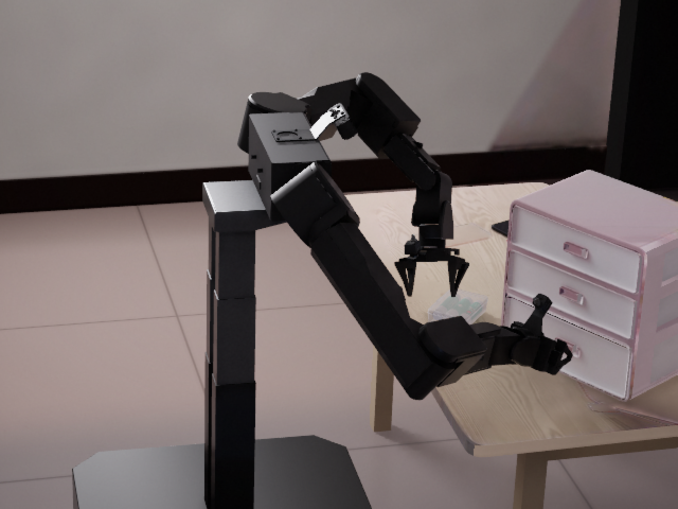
the spot at pixel (415, 381) z-depth	319 cm.
the spot at pixel (636, 441) camera distance	358 cm.
spatial distance the spot at pixel (535, 221) to the spot at pixel (572, 285)	15 cm.
further back: the spot at pixel (572, 285) or the spot at pixel (382, 397)	The spot at pixel (382, 397).
